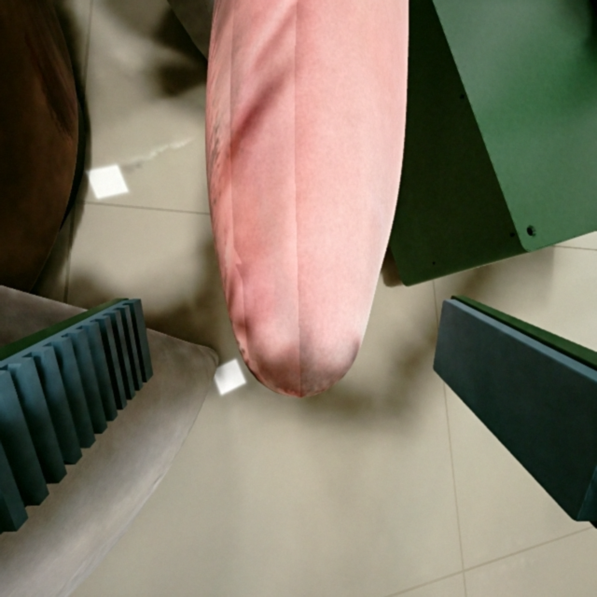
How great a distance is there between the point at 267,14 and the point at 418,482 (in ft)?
1.960

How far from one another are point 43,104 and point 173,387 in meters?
0.300

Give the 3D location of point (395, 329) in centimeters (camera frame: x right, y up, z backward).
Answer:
(17.4, -5.6, -50.7)

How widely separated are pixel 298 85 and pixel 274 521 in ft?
1.641

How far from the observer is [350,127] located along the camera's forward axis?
0.297 ft

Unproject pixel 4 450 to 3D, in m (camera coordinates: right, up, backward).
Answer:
(-0.044, -0.023, -0.042)

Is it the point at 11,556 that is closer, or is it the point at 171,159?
the point at 11,556

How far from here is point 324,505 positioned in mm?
426

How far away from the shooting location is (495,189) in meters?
0.291

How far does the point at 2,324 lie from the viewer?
12.1cm

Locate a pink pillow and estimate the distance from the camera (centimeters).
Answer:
(280, 176), 8.3 centimeters

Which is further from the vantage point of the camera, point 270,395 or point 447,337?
point 270,395

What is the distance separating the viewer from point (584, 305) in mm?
666

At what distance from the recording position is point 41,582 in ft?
0.489

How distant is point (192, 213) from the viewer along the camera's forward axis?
0.434 metres

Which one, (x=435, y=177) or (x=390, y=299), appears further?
(x=390, y=299)

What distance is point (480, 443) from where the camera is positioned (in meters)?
0.524

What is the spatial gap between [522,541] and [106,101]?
3.374 ft
